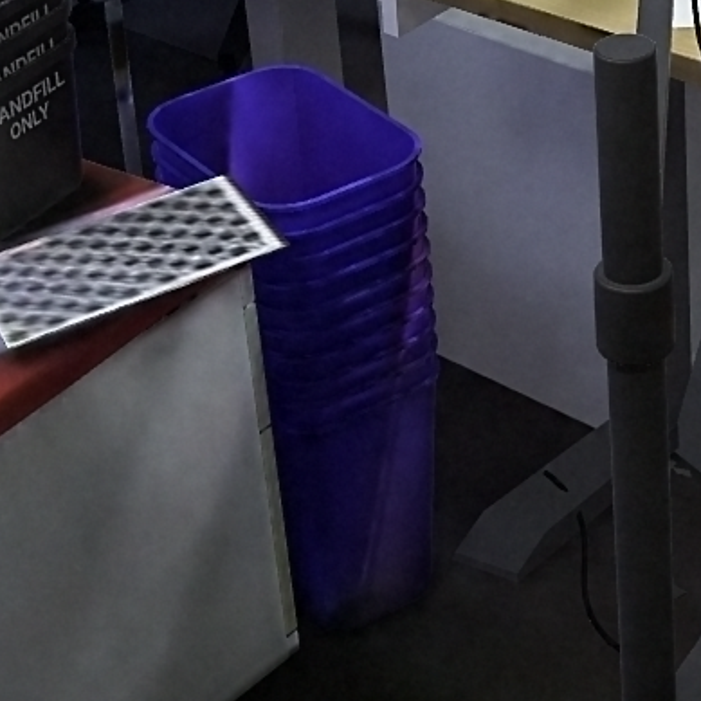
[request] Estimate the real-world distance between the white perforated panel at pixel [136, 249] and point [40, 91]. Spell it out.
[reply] Nineteen centimetres.
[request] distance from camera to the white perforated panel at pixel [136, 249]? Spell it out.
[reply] Two hundred fifty-eight centimetres.
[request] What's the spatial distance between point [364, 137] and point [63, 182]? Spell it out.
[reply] Thirty-four centimetres.
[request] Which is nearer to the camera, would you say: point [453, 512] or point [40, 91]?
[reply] Point [40, 91].
